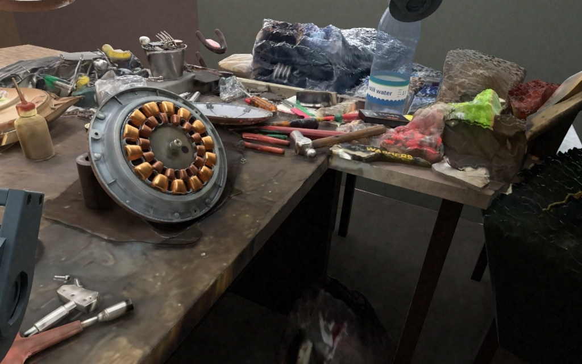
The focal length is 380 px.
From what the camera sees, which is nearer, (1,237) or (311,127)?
(1,237)

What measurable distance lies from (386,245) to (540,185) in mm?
1271

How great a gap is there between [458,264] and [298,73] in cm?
125.3

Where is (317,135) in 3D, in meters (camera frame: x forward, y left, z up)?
(0.778, -0.054, 0.096)

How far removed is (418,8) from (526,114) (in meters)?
0.358

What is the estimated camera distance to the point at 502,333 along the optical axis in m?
0.813

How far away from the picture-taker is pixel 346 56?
103.5 centimetres

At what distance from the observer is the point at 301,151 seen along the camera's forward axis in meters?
0.715

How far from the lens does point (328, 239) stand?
3.665ft

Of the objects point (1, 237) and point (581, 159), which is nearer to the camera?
point (1, 237)

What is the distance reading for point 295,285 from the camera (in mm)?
1273

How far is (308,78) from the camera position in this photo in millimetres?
1050

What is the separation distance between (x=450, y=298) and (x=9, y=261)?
169.4 cm

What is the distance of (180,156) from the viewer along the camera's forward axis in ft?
1.779

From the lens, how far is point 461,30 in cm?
173.5

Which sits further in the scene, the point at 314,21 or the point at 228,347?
the point at 314,21

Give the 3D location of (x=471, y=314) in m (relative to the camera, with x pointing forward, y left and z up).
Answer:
(1.524, -0.724, -0.530)
